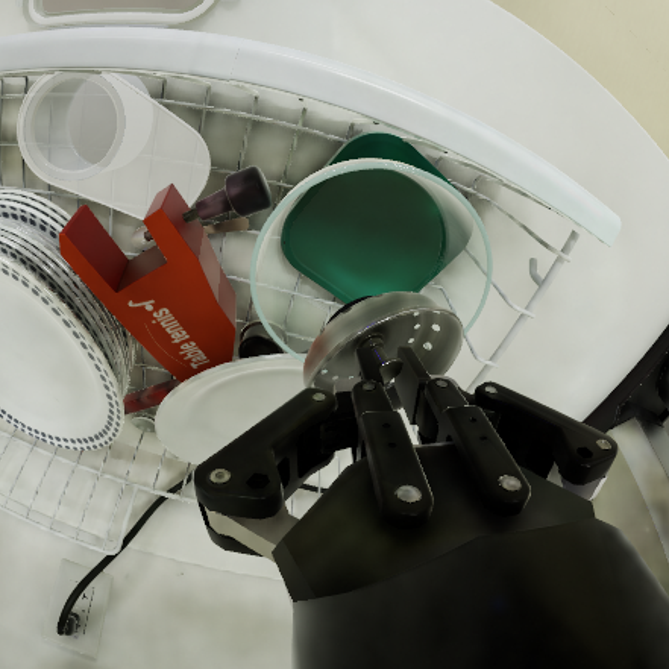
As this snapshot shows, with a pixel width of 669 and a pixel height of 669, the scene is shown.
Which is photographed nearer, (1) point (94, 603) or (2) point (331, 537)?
(2) point (331, 537)

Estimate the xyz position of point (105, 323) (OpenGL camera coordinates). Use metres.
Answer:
(-0.189, 0.010, -0.254)

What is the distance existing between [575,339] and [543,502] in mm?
362

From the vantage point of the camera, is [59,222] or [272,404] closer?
[59,222]

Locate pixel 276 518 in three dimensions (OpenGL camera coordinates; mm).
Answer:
(-14, -46, -80)

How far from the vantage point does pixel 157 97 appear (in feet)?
0.662

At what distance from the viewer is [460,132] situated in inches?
4.64

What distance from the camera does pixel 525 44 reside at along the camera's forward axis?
180mm

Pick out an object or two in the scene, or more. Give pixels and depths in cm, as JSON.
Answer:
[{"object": "white wire dish rack", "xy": [161, 46], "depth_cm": 9.0}]

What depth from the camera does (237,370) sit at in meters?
0.279

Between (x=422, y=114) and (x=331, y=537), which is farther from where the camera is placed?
(x=422, y=114)

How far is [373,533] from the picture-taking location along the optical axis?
0.227ft

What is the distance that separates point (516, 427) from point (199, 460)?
0.358 metres

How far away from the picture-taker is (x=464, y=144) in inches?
4.75

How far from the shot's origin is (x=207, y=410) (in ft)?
1.097

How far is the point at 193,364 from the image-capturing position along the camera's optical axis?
0.290 m

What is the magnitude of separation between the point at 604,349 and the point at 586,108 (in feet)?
0.952

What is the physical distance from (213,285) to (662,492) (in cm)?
56.8
